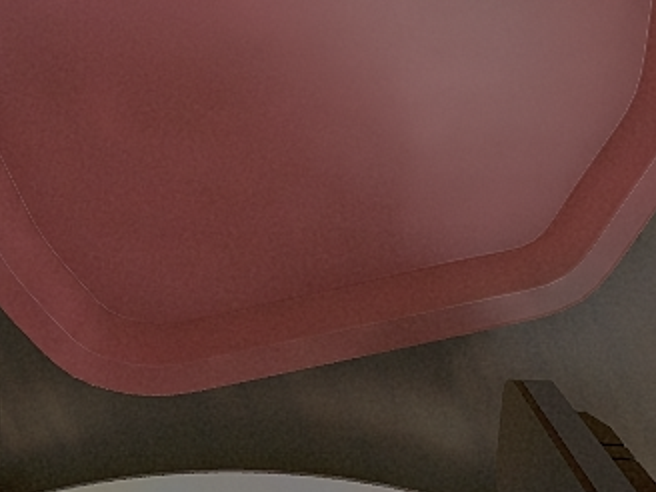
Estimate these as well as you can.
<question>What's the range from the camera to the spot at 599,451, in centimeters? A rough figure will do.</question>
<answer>12 centimeters</answer>
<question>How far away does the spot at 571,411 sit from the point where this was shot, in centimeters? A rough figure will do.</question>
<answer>13 centimeters</answer>
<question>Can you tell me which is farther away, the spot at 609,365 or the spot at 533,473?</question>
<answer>The spot at 609,365</answer>
